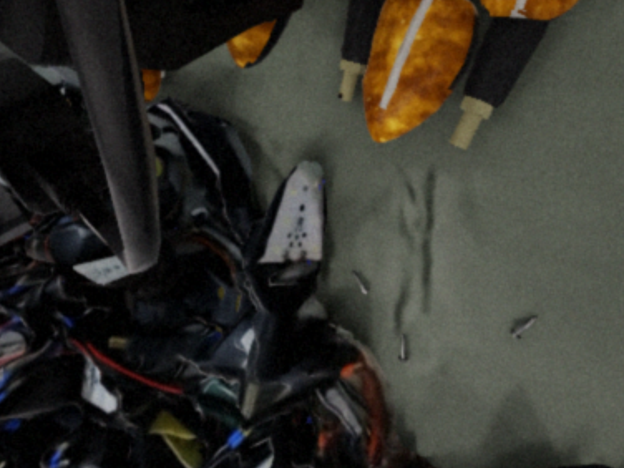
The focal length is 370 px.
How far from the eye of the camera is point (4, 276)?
1.035ft

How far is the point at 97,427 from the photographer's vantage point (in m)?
0.312

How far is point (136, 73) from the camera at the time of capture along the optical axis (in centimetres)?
4.1

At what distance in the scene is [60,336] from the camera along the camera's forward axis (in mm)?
286

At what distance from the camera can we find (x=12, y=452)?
0.305 metres

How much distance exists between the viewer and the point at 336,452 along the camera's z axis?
0.247 metres

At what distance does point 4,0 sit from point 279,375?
0.613 ft

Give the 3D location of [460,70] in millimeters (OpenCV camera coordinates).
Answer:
(61, -68, 130)

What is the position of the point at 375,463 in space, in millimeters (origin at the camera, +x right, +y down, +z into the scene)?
(35, 99, 207)

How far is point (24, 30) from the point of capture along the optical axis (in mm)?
66

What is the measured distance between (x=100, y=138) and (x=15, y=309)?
0.972ft

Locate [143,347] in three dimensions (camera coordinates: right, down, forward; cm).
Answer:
(-9.7, 5.7, 25.9)

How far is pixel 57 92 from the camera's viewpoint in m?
0.109

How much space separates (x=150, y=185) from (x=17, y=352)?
0.316 metres

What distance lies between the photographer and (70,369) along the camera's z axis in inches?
11.84
